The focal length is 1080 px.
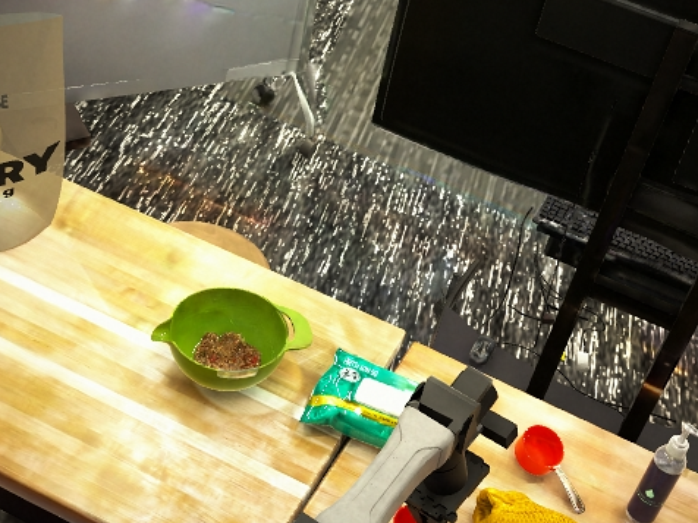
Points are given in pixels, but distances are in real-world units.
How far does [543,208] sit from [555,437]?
1009 mm

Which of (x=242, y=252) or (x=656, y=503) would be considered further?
(x=242, y=252)

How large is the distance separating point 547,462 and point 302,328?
44.6 centimetres

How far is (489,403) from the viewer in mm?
1320

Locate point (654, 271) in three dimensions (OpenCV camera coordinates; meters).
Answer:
(0.723, 0.024, 2.523)

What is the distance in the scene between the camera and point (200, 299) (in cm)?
175.7

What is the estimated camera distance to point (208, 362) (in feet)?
5.694

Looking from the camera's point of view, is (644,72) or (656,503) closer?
(656,503)

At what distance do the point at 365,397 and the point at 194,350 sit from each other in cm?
29.1

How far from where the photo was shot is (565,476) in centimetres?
167.0

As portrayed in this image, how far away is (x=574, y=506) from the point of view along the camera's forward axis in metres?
1.651

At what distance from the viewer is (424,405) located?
1216 millimetres

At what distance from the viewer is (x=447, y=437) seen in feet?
3.901

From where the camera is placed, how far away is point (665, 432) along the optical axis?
2856mm

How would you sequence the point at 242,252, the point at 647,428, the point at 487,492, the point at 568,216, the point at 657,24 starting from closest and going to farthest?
the point at 487,492 → the point at 657,24 → the point at 242,252 → the point at 568,216 → the point at 647,428

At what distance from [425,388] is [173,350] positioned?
0.556 m

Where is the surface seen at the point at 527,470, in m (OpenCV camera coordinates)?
(0.280, 0.330, 1.690)
